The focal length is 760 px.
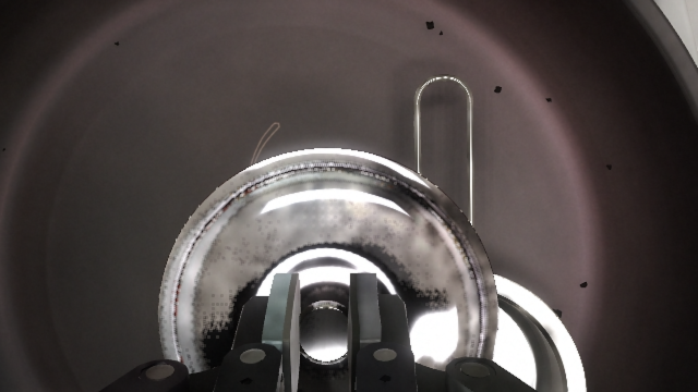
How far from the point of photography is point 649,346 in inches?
11.28

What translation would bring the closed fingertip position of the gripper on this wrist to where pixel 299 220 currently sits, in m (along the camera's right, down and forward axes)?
(-0.007, -0.022, 0.001)

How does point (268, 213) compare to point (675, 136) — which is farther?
point (675, 136)

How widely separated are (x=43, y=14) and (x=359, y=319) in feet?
0.593

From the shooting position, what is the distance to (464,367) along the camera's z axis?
15.4cm

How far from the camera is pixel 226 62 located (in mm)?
292

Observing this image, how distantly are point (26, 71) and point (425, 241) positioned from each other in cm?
17.4

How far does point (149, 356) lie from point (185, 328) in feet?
0.353

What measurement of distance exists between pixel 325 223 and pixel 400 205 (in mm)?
21

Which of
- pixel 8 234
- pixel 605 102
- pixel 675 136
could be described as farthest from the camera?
pixel 8 234

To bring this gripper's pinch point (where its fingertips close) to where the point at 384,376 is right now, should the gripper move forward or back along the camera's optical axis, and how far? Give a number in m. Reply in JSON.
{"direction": "back", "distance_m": 0.052}

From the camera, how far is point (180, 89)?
293mm

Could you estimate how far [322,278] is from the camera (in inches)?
8.14

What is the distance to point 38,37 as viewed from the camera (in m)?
0.282

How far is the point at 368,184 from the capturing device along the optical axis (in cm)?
20.6

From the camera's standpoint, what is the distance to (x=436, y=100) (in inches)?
11.55

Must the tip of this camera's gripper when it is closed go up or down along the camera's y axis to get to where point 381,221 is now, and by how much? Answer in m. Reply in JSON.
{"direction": "up", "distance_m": 0.022}

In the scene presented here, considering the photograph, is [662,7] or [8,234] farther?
[8,234]

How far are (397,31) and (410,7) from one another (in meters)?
0.010

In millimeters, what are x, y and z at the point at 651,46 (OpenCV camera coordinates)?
(97, -48, 242)

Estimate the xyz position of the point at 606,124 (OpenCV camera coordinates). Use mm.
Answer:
(96, -27, 283)

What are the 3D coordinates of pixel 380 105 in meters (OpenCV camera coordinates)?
(0.012, -0.035, 0.294)

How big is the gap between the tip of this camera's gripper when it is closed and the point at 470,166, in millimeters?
94

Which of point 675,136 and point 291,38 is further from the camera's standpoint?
point 291,38

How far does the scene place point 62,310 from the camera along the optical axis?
30.4cm

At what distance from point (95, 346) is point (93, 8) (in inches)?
5.26

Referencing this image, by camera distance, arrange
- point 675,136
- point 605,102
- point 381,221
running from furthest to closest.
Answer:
point 605,102
point 675,136
point 381,221
